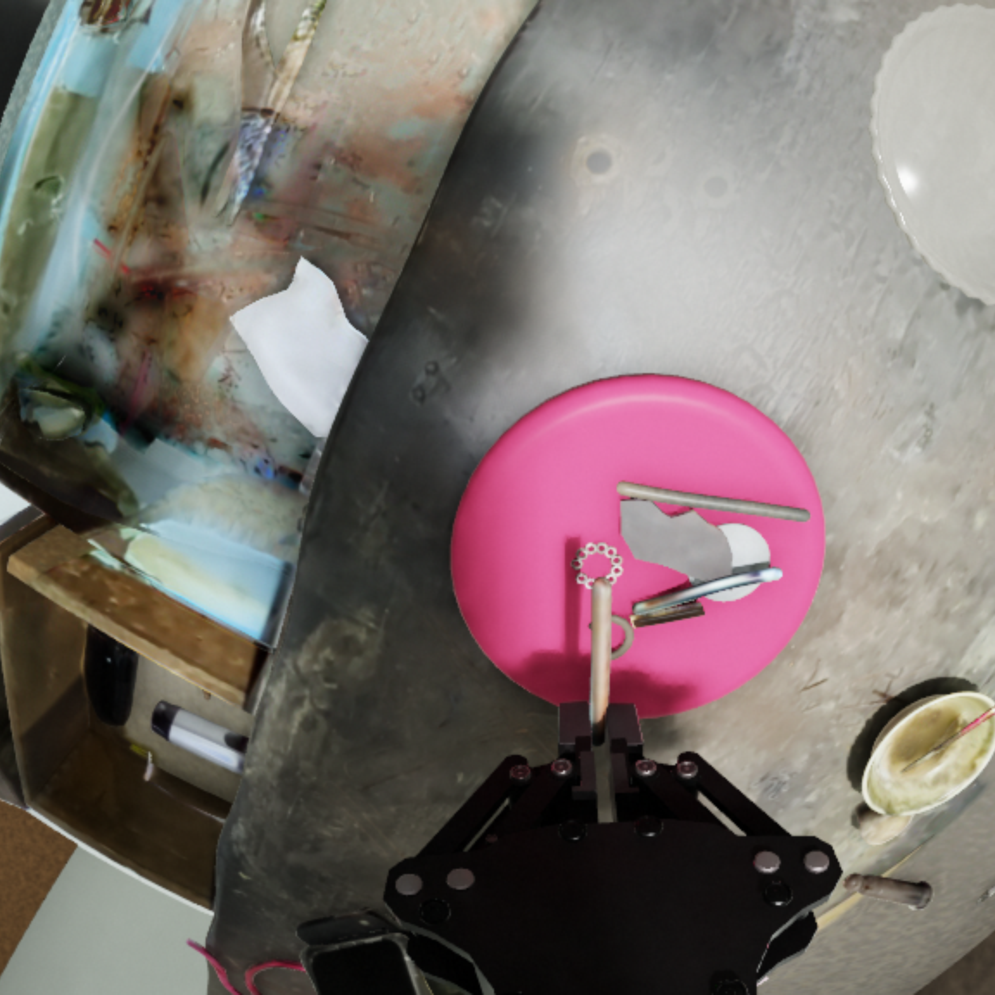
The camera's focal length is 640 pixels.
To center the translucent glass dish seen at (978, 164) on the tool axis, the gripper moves 12.7 cm to the right and 16.4 cm up.
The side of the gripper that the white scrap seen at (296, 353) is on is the left.
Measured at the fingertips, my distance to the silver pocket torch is 32.7 cm.
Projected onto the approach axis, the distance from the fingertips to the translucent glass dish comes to 3.9 cm.
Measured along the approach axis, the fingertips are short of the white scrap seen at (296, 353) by 12.2 cm.
